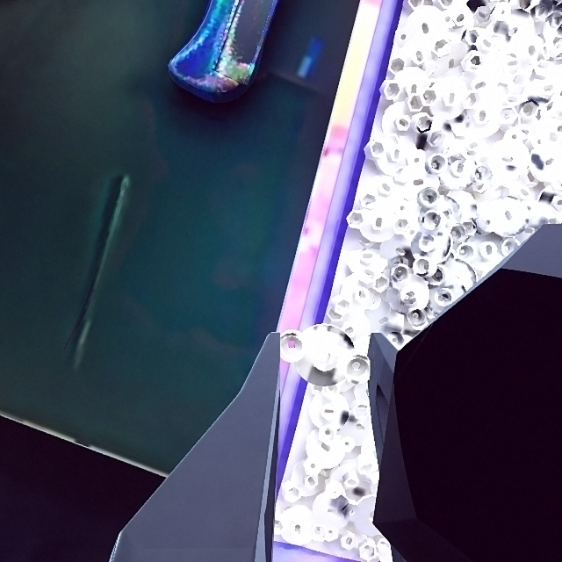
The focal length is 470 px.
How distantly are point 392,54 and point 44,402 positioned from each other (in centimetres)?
24.1

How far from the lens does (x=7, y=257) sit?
0.24 meters

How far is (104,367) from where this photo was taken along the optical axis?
23.9cm

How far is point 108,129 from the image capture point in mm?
235

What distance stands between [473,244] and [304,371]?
0.373 feet

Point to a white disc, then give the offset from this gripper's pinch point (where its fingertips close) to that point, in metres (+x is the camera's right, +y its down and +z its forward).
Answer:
[306, 340], offset (-0.005, -0.002, 0.001)

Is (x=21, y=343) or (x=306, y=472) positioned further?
(x=21, y=343)

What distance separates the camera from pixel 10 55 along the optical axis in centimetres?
23.2

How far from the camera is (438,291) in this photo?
0.663 feet

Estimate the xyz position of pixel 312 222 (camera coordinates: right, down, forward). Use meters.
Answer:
(0.012, -0.022, 0.174)

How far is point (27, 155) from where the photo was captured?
0.23 metres

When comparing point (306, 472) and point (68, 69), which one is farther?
point (68, 69)

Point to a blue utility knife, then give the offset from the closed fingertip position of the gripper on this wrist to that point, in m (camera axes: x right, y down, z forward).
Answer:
(231, 42), offset (-0.036, -0.130, 0.080)

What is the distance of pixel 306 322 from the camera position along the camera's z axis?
0.639 ft

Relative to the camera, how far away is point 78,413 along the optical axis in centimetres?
24.0

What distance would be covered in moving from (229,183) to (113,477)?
673 millimetres

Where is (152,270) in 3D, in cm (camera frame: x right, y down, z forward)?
(-6.5, -0.6, 23.8)

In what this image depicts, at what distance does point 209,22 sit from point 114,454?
21.7 cm

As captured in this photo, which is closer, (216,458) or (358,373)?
(216,458)
